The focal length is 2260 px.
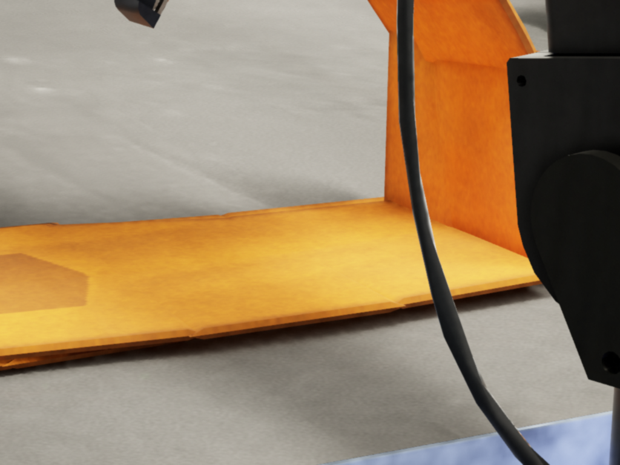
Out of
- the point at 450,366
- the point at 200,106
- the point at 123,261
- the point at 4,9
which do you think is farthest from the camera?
the point at 4,9

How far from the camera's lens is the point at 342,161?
3.472 feet

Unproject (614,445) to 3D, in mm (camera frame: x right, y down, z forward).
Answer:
(80, 56, 590)

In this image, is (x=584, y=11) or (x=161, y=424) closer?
(x=584, y=11)

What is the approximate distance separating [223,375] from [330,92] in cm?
44.6

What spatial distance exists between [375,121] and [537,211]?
570 millimetres

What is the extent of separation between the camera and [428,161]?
927 mm

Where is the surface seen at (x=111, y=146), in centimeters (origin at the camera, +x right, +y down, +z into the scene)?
(-9.3, -4.1, 106.5)

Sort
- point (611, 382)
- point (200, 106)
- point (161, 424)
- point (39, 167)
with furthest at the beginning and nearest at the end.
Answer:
point (200, 106), point (39, 167), point (161, 424), point (611, 382)

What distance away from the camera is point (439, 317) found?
0.516 metres

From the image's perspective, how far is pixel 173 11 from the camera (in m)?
1.384

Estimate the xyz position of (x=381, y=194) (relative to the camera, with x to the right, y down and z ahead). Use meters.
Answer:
(0.032, -0.017, 1.006)

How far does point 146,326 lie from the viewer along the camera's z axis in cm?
78.2

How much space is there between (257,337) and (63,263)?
87 mm

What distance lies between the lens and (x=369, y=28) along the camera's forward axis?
1.362 metres

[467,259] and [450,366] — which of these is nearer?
[450,366]

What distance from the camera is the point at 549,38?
578 mm

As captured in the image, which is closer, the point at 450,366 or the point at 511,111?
the point at 511,111

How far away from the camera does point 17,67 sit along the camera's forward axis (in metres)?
1.216

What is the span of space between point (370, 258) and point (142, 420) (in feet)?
0.569

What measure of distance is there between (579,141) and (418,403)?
0.200 m

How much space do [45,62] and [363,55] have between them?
184 mm

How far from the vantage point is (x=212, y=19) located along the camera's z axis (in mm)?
1365
